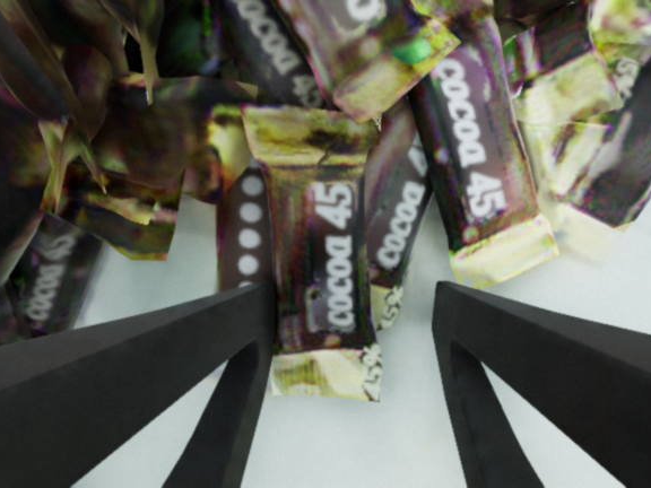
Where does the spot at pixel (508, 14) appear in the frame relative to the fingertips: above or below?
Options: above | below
above
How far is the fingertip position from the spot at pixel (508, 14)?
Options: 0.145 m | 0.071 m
0.071 m
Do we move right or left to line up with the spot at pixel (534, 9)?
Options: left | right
right
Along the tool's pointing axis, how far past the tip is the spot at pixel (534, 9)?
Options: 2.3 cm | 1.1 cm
1.1 cm
